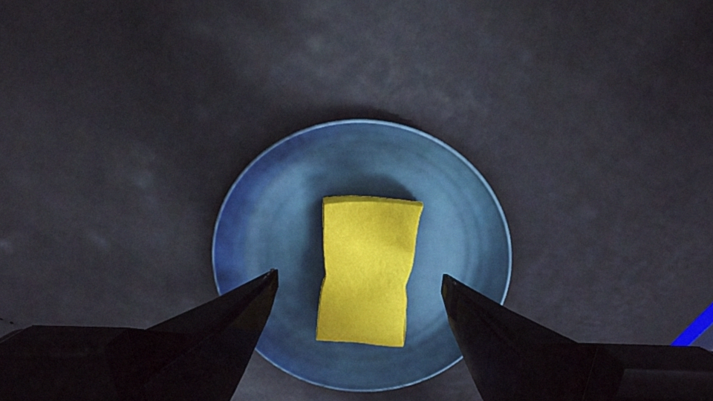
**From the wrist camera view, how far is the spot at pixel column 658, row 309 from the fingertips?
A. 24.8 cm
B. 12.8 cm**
A. 24.8 cm

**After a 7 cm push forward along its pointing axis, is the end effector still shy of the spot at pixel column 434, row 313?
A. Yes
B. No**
B. No

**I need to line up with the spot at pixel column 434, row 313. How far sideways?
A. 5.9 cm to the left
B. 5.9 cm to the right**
B. 5.9 cm to the right

